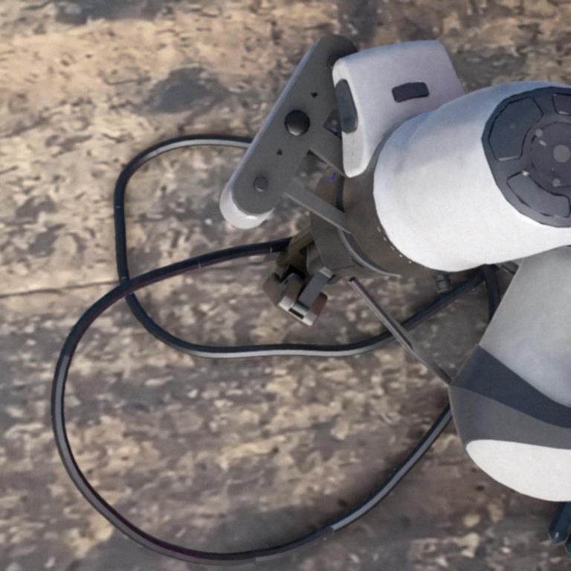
Question: the depth at the spot at <194, 340> in cm? Round it. Don't use digits.
Answer: one hundred sixteen centimetres

Question: please estimate depth for the spot at <320, 24>
In cm, please. Round it. Don't use digits.
Answer: one hundred twenty-three centimetres

Question: What's the camera's distance to the black cable at pixel <413, 459> in cm? Round it. Don't use digits.
Answer: one hundred ten centimetres

Question: How far from the camera would you say the spot at <318, 519> is in cm? Round it. Don't use digits.
Answer: one hundred eleven centimetres

Question: Along the viewing direction, how far away is the spot at <390, 328> in cm? Round it. Don't use digits.
Answer: one hundred one centimetres

